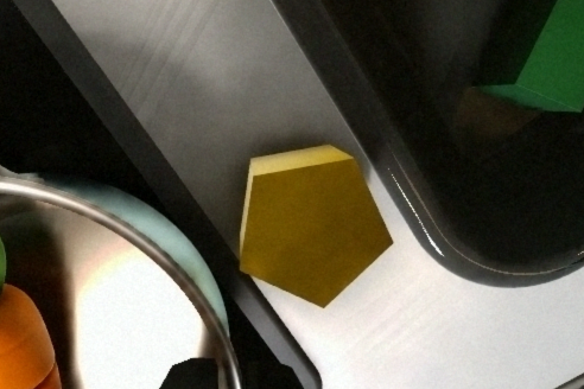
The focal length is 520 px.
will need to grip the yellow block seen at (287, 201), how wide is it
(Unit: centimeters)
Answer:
3.8
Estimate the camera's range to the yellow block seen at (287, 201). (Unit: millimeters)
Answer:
130
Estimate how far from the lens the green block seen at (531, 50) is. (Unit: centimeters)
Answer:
17.6
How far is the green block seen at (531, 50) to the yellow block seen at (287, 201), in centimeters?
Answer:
11.2
